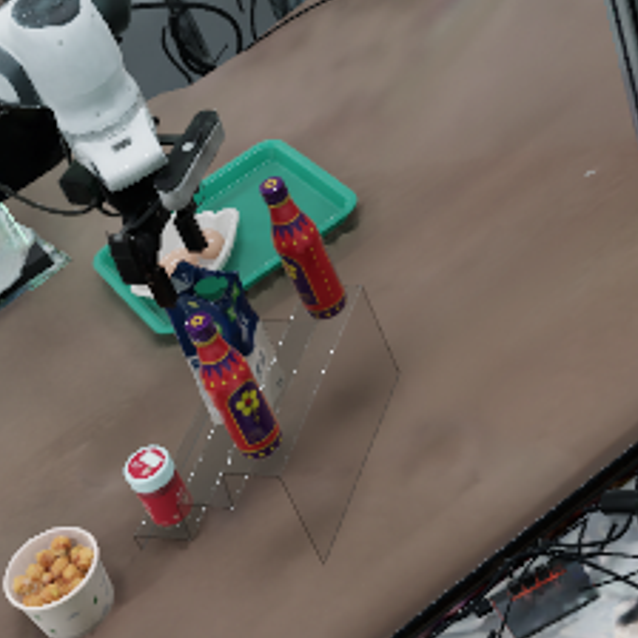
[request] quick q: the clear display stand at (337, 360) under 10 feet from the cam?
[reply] Yes
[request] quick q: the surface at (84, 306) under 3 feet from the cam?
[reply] No
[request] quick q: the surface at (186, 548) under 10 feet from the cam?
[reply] Yes
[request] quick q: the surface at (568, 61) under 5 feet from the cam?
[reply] No
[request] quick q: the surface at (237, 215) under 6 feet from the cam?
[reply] No
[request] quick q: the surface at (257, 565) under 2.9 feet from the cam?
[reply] No
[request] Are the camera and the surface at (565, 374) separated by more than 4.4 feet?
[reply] Yes
